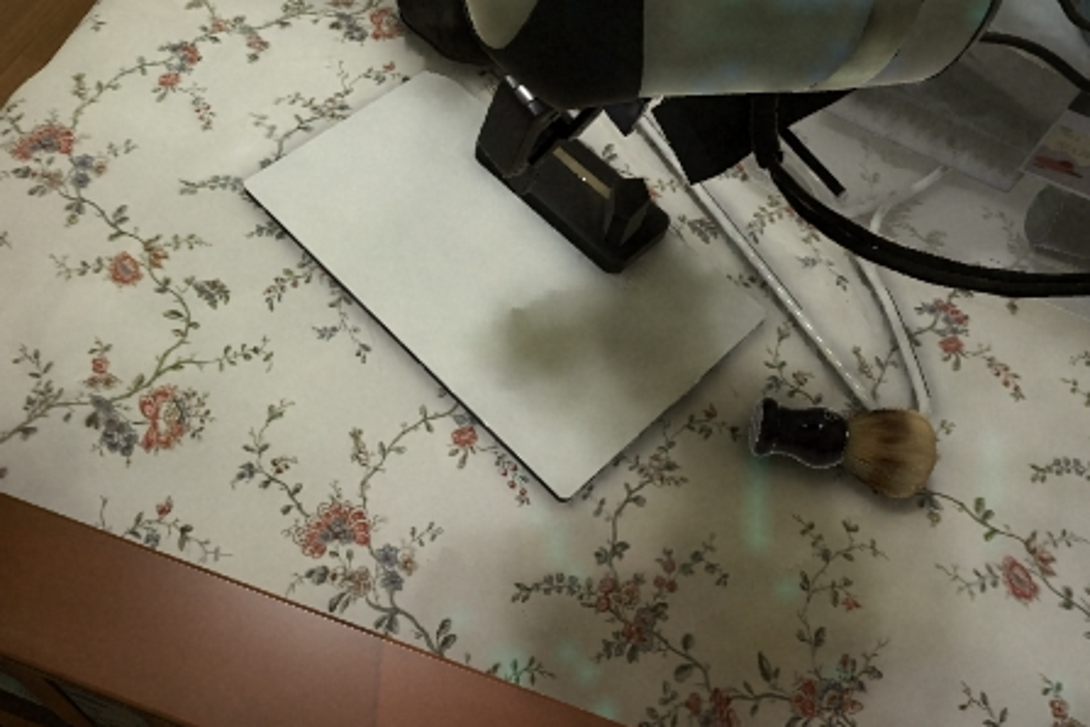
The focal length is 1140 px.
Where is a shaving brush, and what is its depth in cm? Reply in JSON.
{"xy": [859, 442], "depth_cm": 66.5}
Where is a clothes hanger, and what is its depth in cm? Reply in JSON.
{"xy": [698, 191], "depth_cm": 79.3}
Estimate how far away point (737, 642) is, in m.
0.619
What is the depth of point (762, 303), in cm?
75.8
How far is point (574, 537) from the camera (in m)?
0.650
